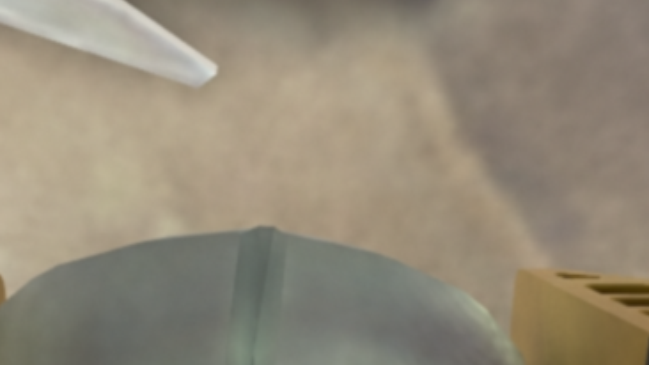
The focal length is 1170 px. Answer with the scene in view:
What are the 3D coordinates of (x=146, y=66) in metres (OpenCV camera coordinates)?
(-0.033, -0.021, 0.216)

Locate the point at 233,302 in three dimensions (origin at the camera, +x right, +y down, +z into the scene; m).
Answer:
(-0.011, 0.015, 0.141)

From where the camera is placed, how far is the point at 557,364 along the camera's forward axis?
0.16 m

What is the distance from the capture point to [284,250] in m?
0.15

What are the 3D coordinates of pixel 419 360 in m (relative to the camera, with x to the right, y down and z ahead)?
(0.012, 0.022, 0.142)

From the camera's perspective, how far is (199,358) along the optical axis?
0.444ft

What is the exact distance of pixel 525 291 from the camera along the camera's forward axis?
0.583ft

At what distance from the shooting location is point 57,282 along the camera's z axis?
0.15m

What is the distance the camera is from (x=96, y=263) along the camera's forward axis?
0.502ft

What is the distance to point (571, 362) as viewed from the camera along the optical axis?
15.3 cm

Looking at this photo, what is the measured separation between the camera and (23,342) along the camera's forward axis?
150 mm

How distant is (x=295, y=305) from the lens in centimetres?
14.1
